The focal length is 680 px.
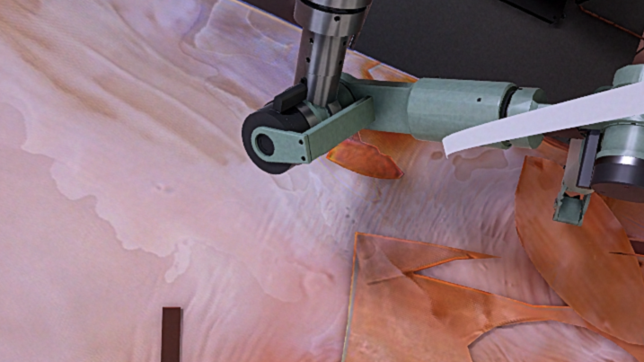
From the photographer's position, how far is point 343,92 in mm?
701

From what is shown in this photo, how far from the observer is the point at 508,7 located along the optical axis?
132.5cm

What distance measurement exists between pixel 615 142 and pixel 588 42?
0.88 m

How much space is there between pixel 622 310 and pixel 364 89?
1.640ft

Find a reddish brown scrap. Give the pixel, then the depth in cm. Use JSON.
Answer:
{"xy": [360, 163], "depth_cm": 87.7}

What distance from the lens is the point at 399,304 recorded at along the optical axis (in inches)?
33.95

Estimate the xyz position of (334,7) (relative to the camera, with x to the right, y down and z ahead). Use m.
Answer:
(0.011, -0.151, 0.596)

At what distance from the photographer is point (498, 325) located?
0.89 metres

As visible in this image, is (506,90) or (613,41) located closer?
(506,90)

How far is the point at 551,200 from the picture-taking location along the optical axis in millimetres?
928

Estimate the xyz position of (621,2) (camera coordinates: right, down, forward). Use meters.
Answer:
(0.596, -0.356, 1.364)

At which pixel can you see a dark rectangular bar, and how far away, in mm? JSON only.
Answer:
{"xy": [172, 361], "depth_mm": 814}

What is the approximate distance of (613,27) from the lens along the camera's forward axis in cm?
136.0

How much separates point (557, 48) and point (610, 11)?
5.41 inches

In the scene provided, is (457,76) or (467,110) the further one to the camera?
(457,76)

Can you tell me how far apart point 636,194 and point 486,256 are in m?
0.36

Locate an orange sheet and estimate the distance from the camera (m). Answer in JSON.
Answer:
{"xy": [430, 339], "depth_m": 0.866}

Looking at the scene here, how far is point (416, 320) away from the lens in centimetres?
86.5

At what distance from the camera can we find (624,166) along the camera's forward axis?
539 millimetres

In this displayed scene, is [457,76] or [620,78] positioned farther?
[457,76]
